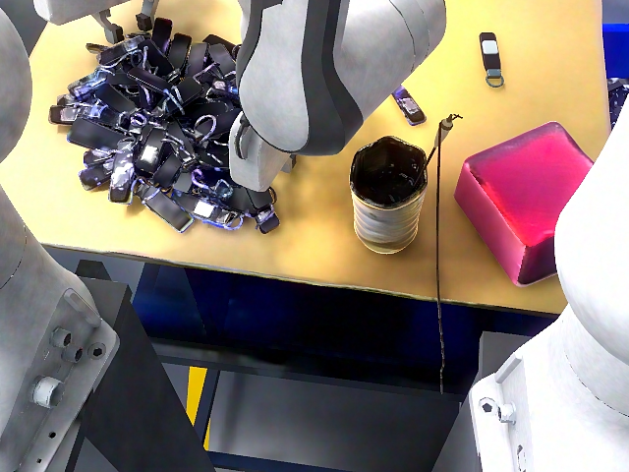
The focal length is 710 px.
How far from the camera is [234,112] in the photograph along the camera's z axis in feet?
2.414

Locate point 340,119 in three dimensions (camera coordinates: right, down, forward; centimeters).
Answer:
(1.8, -7.9, 48.2)

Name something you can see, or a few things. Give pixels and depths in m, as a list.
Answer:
- white cup (383, 213): 0.642 m

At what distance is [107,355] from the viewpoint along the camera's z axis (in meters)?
0.627

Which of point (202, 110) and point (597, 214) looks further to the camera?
point (202, 110)

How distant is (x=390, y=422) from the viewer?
5.897 ft

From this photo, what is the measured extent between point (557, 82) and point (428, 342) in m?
0.413

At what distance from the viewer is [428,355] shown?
1.028m

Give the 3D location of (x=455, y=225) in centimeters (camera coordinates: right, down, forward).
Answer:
(14.2, -1.0, 71.9)

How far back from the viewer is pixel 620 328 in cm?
27.8

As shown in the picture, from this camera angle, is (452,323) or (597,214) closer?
(597,214)

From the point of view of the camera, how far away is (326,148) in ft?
1.663

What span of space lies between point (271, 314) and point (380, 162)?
1.463 ft

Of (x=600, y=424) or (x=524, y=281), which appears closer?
(x=600, y=424)

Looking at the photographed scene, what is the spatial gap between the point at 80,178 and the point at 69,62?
0.618 feet

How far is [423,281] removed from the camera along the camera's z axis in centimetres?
68.5

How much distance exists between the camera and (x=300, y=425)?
1797 mm

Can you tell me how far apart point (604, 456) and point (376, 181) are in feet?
1.028
